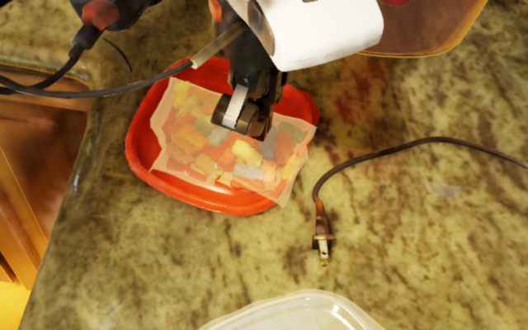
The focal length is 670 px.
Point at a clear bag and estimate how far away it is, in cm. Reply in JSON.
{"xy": [204, 150], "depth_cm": 58.7}
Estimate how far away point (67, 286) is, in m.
0.539
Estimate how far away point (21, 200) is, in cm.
100.7
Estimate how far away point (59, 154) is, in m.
0.866
